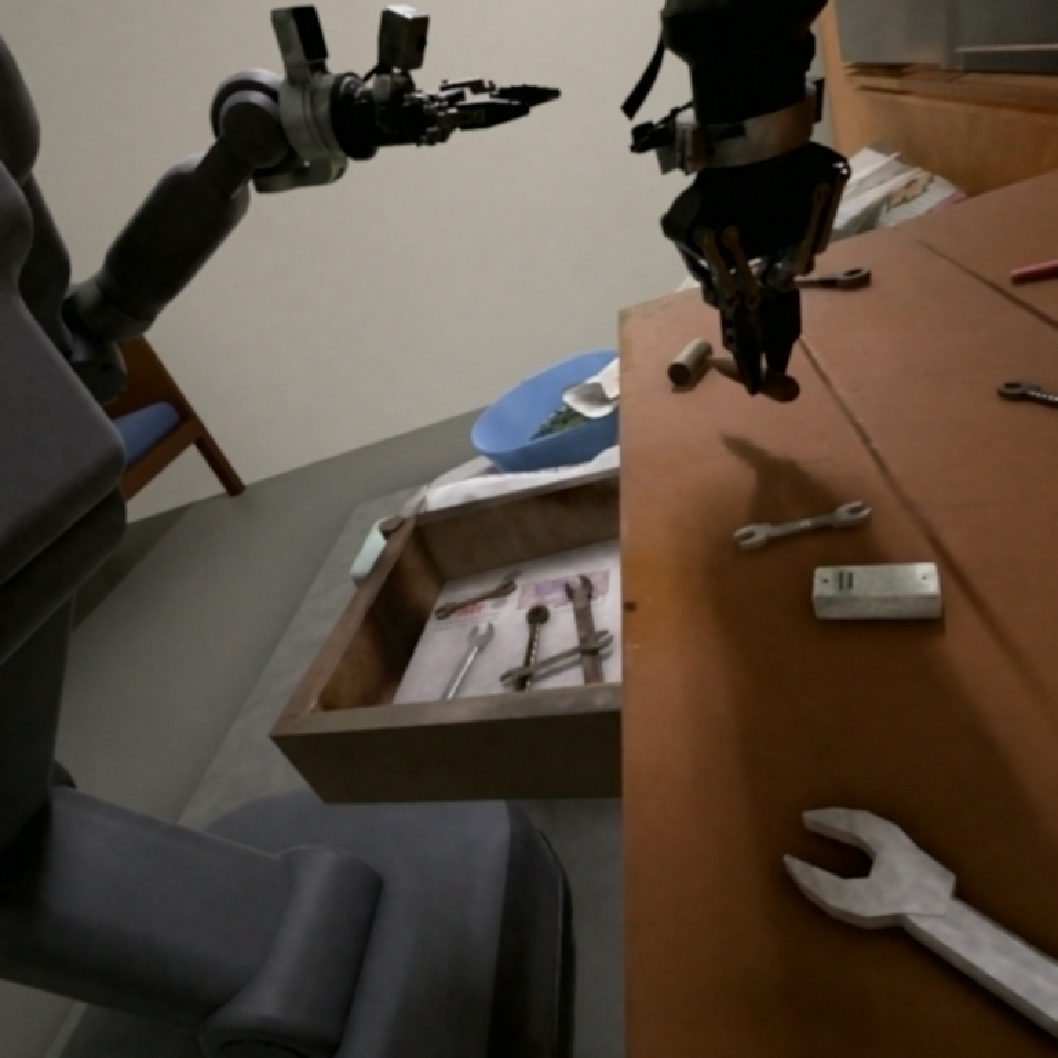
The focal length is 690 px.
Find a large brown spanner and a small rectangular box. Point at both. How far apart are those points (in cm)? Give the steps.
Large brown spanner: at (584, 627), depth: about 54.3 cm
Small rectangular box: at (883, 593), depth: about 28.7 cm
Difference in the image plane: about 11.6 cm
Depth difference = 54.3 - 28.7 = 25.6 cm
Distance = sqrt(difference in the image plane^2 + depth difference^2) = sqrt(11.6^2 + 25.6^2) = 28.1 cm
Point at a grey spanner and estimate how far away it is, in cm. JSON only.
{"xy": [909, 872], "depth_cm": 20.3}
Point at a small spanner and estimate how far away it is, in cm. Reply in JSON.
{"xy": [843, 514], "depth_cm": 35.2}
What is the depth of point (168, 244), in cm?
70.2
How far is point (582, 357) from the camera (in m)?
1.405
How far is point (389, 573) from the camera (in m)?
0.607
